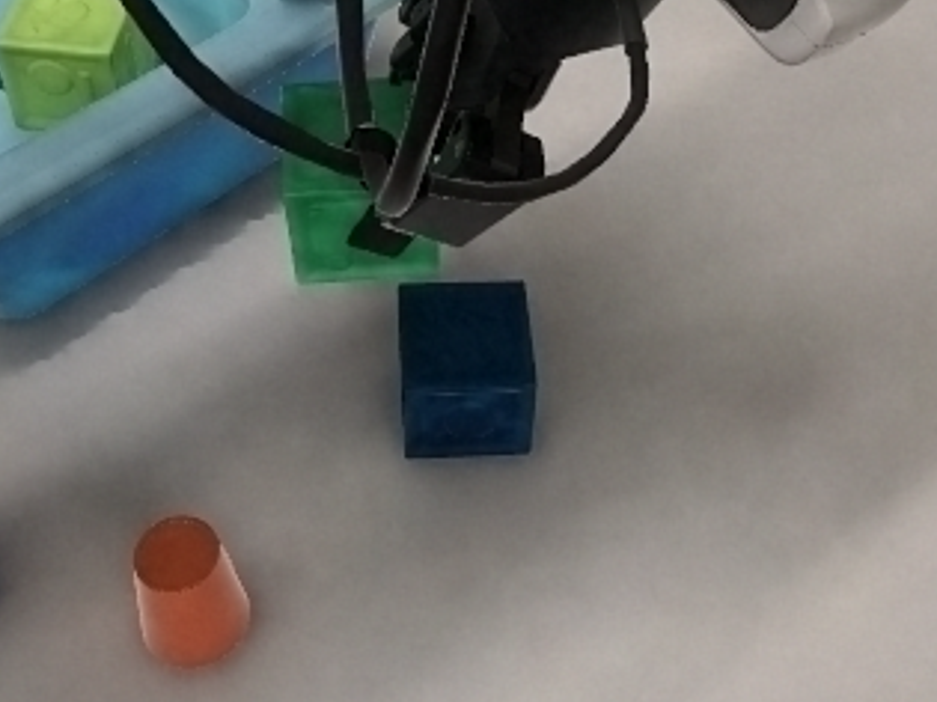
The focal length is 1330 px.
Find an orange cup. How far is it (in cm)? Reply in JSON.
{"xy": [176, 587], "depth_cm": 46.8}
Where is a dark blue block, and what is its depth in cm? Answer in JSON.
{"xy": [456, 409], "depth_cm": 54.1}
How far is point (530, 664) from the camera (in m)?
0.509
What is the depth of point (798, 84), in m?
0.733
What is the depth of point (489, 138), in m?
0.396
